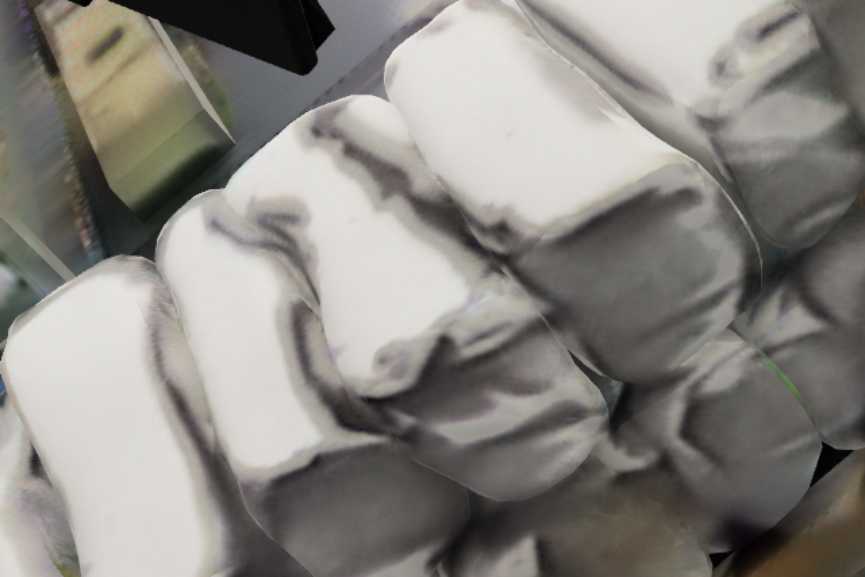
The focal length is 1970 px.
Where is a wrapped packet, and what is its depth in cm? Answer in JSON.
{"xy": [481, 112], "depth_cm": 65.5}
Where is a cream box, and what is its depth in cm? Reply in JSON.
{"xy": [170, 137], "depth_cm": 112.9}
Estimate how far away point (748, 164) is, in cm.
59.7
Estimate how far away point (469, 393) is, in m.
0.58
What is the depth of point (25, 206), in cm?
127.6
